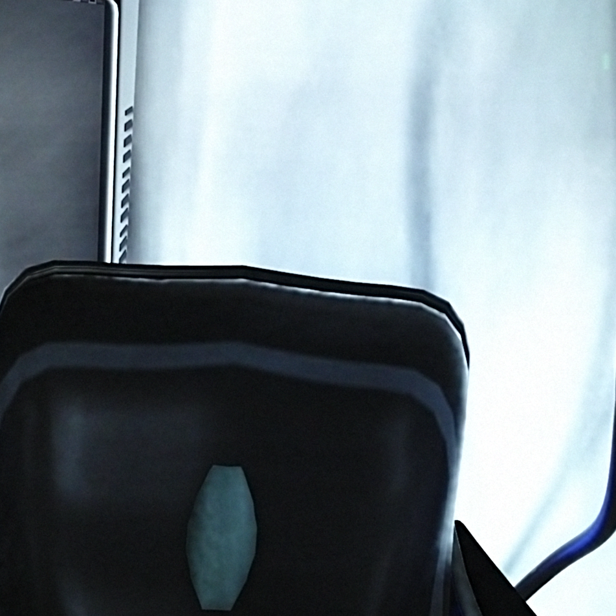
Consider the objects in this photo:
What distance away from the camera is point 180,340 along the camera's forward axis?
76 mm

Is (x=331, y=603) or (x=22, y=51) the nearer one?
(x=331, y=603)

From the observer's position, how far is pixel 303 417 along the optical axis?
0.07 metres

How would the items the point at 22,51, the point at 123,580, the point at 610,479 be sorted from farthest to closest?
the point at 610,479, the point at 22,51, the point at 123,580

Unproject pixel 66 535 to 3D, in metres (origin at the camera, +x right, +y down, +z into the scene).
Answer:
(-0.022, 0.021, 0.070)

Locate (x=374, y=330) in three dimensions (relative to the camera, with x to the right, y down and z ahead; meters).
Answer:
(0.007, 0.002, 0.080)

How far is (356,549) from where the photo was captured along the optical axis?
72mm

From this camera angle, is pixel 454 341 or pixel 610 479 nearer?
pixel 454 341

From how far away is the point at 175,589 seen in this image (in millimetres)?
70

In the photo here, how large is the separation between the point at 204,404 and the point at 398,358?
0.066 feet

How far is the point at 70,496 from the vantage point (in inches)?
2.76

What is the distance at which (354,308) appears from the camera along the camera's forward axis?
82 mm

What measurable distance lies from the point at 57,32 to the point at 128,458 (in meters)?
0.07

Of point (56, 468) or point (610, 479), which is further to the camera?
point (610, 479)

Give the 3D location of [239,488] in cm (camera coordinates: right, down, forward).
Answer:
(-0.6, 1.7, 7.1)

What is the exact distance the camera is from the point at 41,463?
2.79 inches

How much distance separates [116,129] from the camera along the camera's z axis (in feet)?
0.42

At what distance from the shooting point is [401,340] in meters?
0.08

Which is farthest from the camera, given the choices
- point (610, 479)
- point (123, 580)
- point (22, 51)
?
point (610, 479)

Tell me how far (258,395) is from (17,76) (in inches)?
2.83

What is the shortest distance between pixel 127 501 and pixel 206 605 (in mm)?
12

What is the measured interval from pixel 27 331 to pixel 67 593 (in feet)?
0.08
